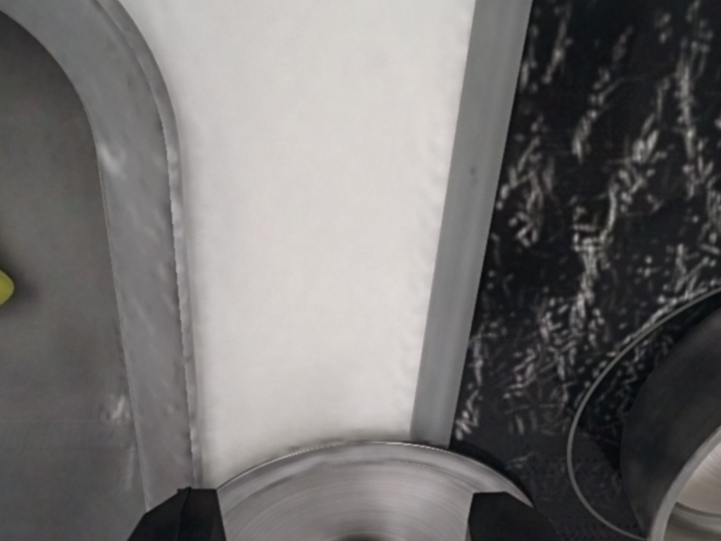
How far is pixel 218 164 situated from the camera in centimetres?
11.7

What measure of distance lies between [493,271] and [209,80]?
6.4cm

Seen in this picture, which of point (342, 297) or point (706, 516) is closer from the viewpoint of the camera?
point (342, 297)

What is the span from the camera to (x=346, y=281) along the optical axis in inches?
5.18

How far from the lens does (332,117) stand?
0.11 metres

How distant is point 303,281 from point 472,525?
5.9cm

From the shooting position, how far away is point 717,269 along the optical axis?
0.13 m

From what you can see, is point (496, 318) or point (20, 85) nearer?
point (496, 318)

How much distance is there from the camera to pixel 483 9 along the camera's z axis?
0.342 feet

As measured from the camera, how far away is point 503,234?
12.4 cm

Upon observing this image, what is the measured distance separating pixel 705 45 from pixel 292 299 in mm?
88

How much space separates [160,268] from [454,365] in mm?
64

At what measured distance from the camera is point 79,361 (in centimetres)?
22.0

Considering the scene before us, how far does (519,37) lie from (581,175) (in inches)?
1.13

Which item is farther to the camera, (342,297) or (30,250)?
(30,250)

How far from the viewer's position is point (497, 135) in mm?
114

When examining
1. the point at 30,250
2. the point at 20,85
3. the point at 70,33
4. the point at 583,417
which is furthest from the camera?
the point at 30,250

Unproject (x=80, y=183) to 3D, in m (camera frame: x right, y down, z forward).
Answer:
(-0.081, -0.025, 0.189)

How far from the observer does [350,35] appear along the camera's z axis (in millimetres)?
108

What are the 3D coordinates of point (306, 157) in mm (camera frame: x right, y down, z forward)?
(-10, -20, 118)

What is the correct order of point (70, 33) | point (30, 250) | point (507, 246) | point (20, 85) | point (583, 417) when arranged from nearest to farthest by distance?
point (70, 33)
point (507, 246)
point (583, 417)
point (20, 85)
point (30, 250)

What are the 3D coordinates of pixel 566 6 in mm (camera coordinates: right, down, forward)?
(33, -42, 104)

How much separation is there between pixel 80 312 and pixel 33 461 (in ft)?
0.17
